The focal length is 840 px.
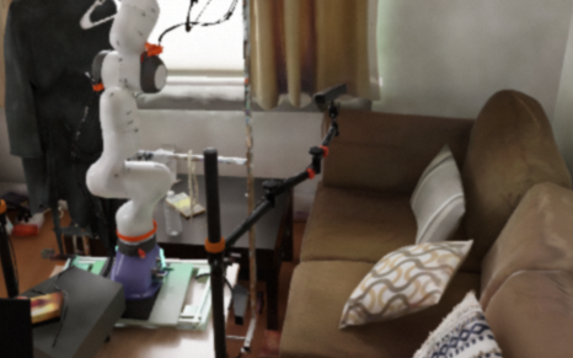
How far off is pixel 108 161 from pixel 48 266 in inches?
70.32

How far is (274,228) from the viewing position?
3.443 meters

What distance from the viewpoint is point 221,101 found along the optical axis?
13.129 feet

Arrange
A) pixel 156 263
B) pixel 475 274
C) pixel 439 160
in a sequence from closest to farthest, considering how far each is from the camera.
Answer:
pixel 156 263 < pixel 475 274 < pixel 439 160

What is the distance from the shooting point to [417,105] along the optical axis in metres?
3.979

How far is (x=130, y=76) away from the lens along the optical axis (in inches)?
90.74

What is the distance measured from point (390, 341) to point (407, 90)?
1.489m

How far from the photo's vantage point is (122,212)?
2.504 m

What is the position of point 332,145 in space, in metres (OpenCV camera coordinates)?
(0.198, -0.143, 3.640)

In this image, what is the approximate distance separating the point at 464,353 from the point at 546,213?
69.2 cm

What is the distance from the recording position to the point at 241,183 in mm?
3756

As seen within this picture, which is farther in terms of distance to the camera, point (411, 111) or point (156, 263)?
point (411, 111)

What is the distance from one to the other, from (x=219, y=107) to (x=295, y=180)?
1.762 m

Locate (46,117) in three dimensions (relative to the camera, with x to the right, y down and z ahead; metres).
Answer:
(-0.845, -0.217, 2.912)

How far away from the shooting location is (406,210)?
11.712 ft

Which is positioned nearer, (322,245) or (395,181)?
(322,245)

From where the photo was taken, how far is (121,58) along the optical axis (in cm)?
232.1
